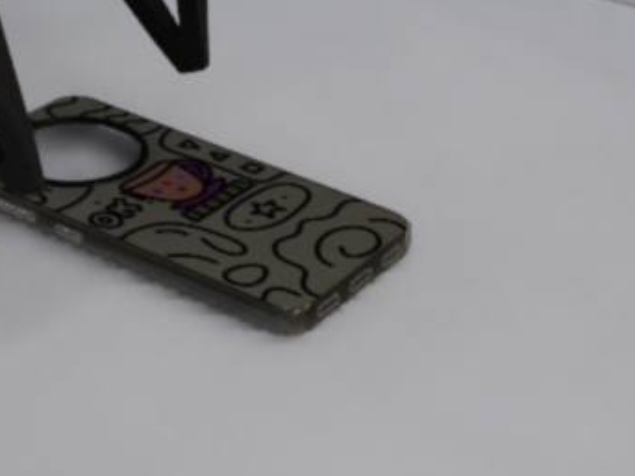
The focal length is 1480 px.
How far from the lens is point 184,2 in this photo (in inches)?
21.02

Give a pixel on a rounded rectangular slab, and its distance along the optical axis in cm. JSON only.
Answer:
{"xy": [250, 273], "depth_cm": 49.2}

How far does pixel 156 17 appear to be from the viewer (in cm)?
54.6

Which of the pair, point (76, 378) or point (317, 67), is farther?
point (317, 67)

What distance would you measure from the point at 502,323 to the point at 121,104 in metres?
0.207

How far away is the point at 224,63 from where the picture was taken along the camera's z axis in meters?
0.659

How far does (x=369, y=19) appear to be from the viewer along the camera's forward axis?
2.334 ft

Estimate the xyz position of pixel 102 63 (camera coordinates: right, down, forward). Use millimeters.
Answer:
(-94, -76, 652)

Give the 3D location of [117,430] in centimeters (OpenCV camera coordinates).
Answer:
(-5.9, 5.7, 43.3)

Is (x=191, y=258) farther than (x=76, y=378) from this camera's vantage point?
Yes

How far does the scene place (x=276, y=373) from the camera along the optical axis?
463mm

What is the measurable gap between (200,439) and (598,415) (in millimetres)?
122

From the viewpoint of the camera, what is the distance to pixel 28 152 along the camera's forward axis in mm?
473

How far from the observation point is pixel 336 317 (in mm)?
492

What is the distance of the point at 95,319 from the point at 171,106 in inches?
6.30

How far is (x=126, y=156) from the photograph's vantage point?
1.902 ft

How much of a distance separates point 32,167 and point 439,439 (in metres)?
0.157

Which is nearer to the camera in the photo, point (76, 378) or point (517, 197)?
point (76, 378)
